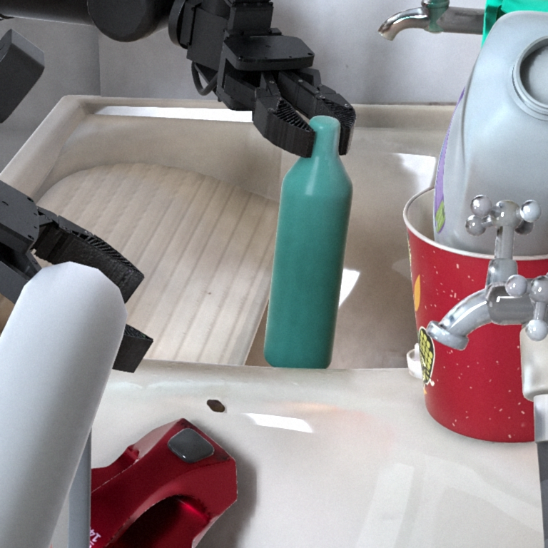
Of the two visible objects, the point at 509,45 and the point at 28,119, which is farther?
the point at 28,119

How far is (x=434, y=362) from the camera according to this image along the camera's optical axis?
1520mm

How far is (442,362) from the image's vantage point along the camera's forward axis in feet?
4.960

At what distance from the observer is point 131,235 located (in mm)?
2019

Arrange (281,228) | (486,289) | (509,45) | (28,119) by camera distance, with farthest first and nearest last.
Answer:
(28,119) → (281,228) → (509,45) → (486,289)

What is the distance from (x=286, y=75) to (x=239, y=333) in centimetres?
24.6

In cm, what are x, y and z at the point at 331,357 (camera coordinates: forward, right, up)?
(186.0, 5.3, -7.6)

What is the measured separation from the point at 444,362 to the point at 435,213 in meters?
0.113

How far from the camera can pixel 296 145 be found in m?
1.771

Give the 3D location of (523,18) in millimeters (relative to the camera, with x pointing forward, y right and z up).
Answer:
(1333, 164, 168)

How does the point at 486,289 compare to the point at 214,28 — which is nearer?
the point at 486,289

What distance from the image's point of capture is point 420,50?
218.4 cm

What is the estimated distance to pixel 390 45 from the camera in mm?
2187

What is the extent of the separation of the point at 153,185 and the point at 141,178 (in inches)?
0.82

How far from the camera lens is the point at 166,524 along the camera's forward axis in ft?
5.057

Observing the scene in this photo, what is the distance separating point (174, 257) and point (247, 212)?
17.7 cm

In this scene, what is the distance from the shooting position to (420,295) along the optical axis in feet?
4.949
